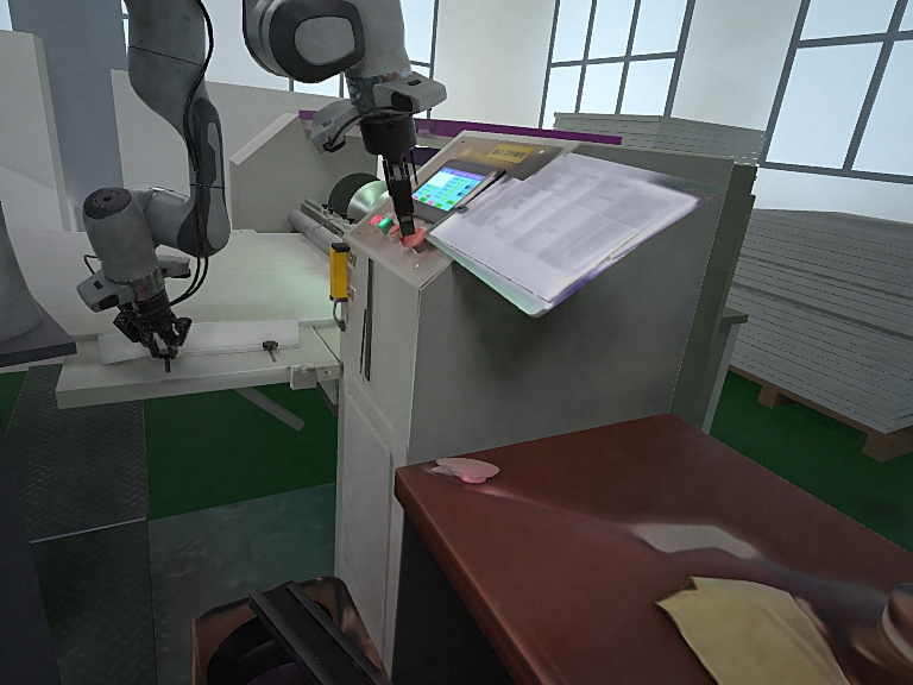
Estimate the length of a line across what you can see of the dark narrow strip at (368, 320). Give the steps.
Physical size ~ 23.1 cm
Endpoints: (367, 379), (371, 259)
Size in the image = sqrt((371 - 367)**2 + (379 - 259)**2) = 120 px
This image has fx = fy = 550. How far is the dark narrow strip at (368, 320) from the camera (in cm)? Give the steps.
Distance from the camera = focal length * physical size / size in the image = 550 * 23.1 / 120 = 105.9 cm
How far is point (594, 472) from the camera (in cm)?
94.4
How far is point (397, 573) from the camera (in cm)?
100.1
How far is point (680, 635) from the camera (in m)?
0.639
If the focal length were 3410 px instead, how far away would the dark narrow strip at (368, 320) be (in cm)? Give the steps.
Distance from the camera = focal length * physical size / size in the image = 3410 * 23.1 / 120 = 656.4 cm
